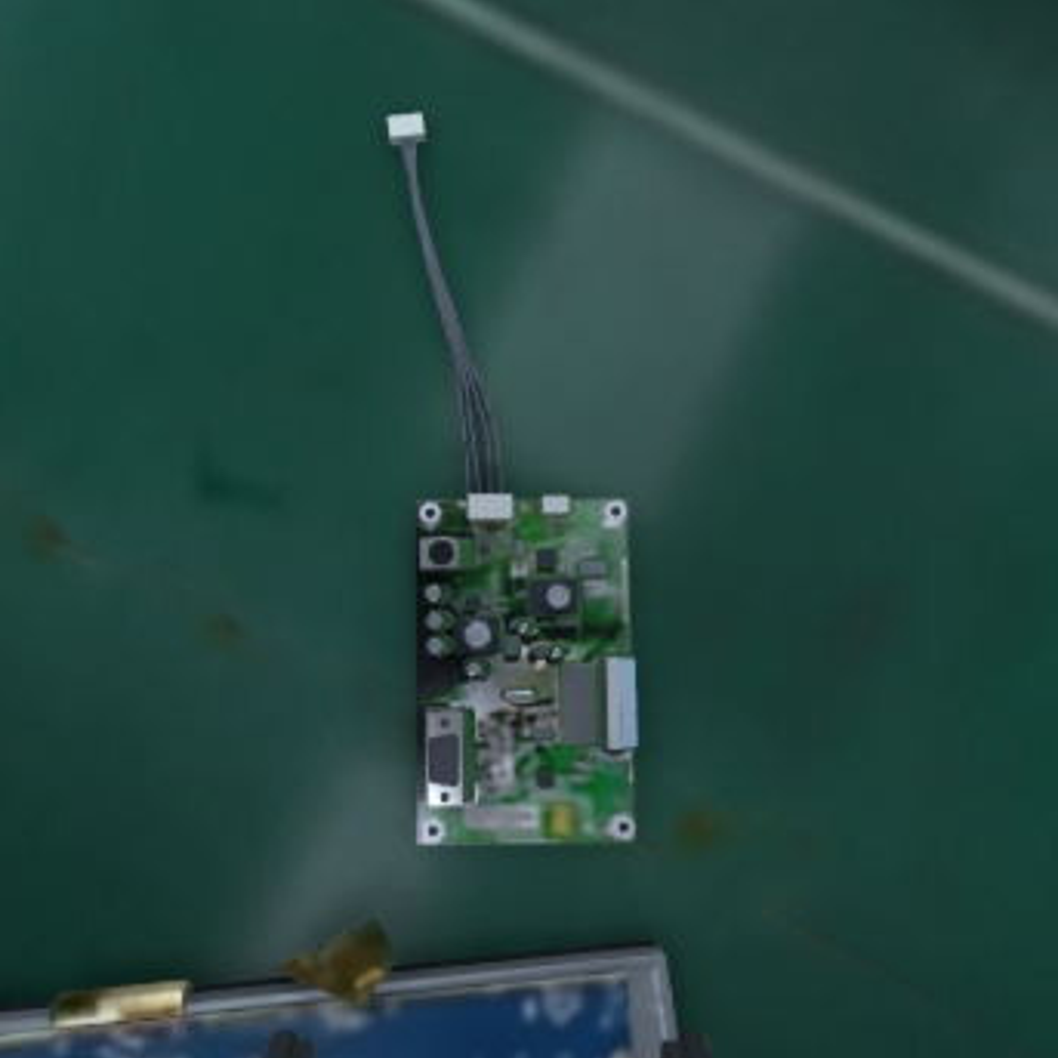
I'm curious how wide the green circuit board is. Round it.
Answer: 3 in.
I'd like the real length of the green circuit board, please. Round it.
Answer: 5 in.
What's the spatial distance between the green circuit board near (x=501, y=754) and the grey cable near (x=402, y=131)? Round it.
Answer: 9 in.
